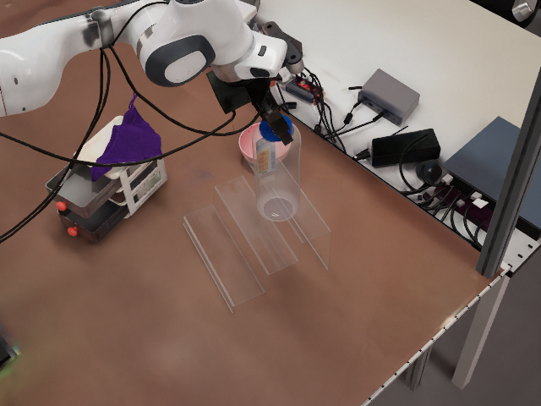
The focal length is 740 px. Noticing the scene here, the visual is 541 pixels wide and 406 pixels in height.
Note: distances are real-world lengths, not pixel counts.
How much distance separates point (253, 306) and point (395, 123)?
68.4 cm

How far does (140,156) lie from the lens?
1.73 meters

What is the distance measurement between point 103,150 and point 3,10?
0.91 m

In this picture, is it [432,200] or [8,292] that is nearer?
[8,292]

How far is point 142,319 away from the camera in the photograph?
1.64 m

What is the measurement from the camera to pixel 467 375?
7.317 ft

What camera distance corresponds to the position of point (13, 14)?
2362 millimetres

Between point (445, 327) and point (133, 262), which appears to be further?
point (133, 262)

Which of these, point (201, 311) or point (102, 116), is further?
point (102, 116)

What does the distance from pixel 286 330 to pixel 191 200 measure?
1.436 ft

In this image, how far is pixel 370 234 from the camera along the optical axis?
5.809 ft

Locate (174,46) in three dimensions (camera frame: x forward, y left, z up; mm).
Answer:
(1128, 145, 236)

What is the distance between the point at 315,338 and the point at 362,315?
11.8 cm

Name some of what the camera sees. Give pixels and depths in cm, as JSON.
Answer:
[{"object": "gray electronic box", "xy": [379, 96], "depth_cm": 203.6}, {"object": "clear storage rack", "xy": [252, 242], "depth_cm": 165.7}, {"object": "big adapter", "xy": [422, 151], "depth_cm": 190.4}]

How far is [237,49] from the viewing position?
118.3 centimetres

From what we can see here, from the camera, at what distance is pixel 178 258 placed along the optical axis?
5.718 feet

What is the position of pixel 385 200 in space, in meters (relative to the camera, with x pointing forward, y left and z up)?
(1.837, -0.285, 0.007)

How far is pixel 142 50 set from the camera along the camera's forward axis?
1.15m
